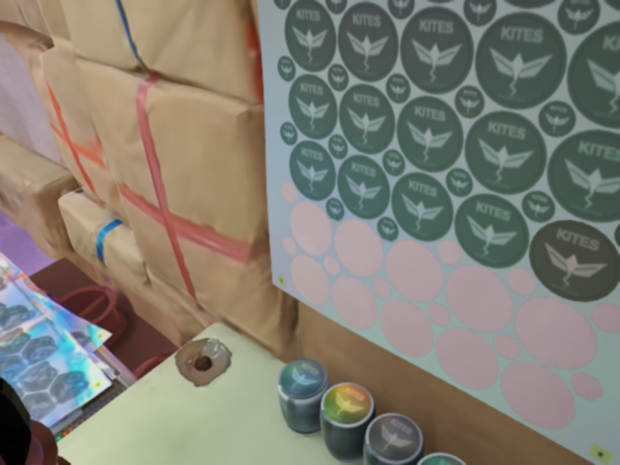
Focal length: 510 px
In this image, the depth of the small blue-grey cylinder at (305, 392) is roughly 54.8 cm.
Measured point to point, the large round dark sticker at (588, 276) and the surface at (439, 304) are 10.9 cm apart.
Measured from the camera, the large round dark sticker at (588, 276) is 29.0 cm away.
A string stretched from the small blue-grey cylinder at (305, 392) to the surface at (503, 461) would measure 20.1 cm.
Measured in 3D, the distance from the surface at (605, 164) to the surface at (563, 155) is 2.1 cm.
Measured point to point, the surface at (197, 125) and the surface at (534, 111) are 34.5 cm apart.
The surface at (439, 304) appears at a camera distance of 37.5 cm.
